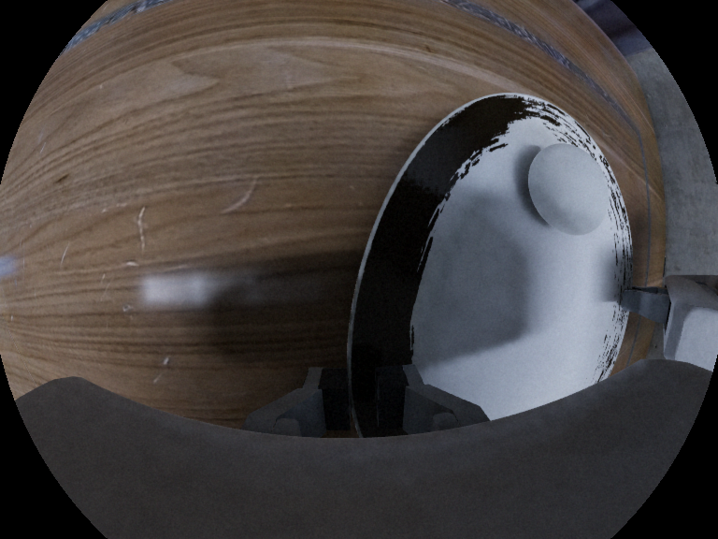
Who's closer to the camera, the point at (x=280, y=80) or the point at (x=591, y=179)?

The point at (x=591, y=179).

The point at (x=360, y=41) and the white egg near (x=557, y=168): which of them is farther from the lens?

The point at (x=360, y=41).

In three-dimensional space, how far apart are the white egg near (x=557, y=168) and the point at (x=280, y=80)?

13.3 cm.

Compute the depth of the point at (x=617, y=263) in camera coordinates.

13.7 cm.

